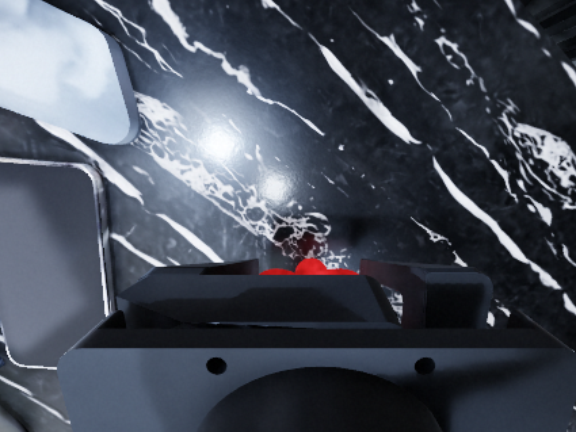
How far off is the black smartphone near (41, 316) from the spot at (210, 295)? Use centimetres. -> Around 18.8 cm.
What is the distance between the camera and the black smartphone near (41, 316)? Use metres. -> 0.190 m from the camera.
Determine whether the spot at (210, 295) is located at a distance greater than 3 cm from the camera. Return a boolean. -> True
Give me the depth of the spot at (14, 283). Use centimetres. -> Depth: 18.6 cm.
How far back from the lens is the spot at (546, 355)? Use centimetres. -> Approximately 4.9 cm.
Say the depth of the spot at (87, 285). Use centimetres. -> Looks like 18.3 cm.
